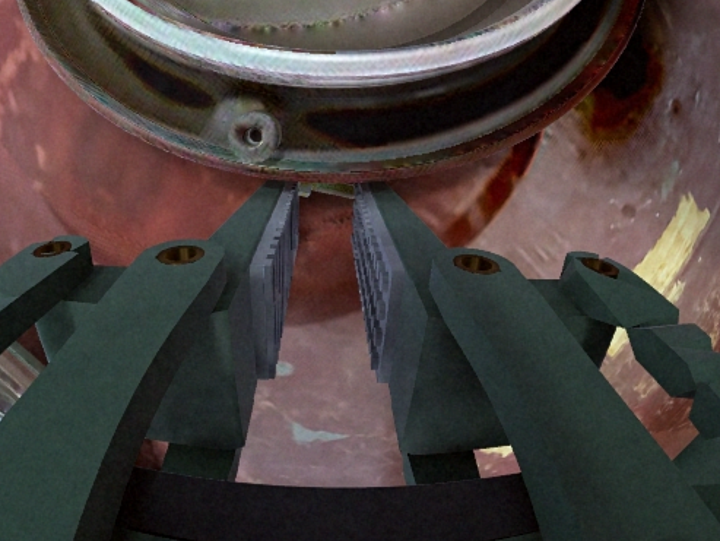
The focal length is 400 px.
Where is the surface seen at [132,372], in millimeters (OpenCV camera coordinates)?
(-16, 8, 24)

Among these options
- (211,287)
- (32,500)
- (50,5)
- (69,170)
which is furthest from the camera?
(69,170)

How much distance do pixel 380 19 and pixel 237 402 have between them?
10.3cm

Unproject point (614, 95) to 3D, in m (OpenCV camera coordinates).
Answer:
(0.094, -0.061, 0.114)

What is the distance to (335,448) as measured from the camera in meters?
0.168

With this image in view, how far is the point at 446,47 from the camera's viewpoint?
0.220 ft

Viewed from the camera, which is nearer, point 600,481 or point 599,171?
point 600,481

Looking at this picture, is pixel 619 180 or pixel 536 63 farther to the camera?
pixel 619 180

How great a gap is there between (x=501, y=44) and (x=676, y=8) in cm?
12.3

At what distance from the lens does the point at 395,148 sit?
9.3 centimetres

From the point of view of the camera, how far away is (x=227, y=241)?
6.1cm

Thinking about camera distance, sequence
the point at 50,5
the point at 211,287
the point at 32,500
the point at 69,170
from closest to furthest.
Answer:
1. the point at 32,500
2. the point at 211,287
3. the point at 50,5
4. the point at 69,170

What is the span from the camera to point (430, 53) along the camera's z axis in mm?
67

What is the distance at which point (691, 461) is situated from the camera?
0.218m

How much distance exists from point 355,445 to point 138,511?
0.531 ft

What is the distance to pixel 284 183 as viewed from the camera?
0.102 meters

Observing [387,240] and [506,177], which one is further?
[506,177]

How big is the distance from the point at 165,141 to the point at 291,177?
3.2 cm

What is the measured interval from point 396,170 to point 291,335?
0.253 feet

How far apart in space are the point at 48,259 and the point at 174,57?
0.063m

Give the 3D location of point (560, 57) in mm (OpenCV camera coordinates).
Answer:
(55, -55, 86)

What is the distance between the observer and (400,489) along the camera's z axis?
0.93 inches

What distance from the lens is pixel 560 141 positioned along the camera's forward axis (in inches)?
4.72
